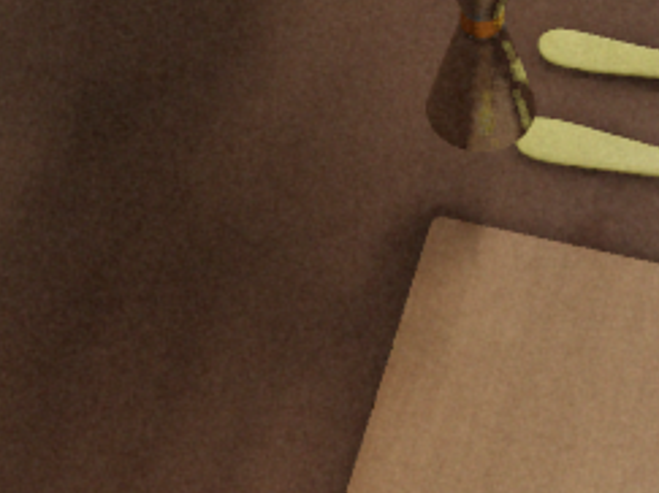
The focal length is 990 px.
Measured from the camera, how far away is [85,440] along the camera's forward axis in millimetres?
423

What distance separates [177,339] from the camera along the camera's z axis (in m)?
0.440

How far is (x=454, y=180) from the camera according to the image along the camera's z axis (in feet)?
1.515

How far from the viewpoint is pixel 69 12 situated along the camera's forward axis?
0.539m

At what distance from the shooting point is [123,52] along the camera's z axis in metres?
0.522

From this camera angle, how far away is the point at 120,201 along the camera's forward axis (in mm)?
478

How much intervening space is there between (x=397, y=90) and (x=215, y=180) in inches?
3.85

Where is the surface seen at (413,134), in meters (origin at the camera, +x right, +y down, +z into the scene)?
(0.041, -0.054, 0.477)

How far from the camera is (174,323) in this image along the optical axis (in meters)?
0.444

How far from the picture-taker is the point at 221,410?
421mm

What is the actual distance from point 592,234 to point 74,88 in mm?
262

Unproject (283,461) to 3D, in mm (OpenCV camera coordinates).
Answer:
(-17, 87, 407)
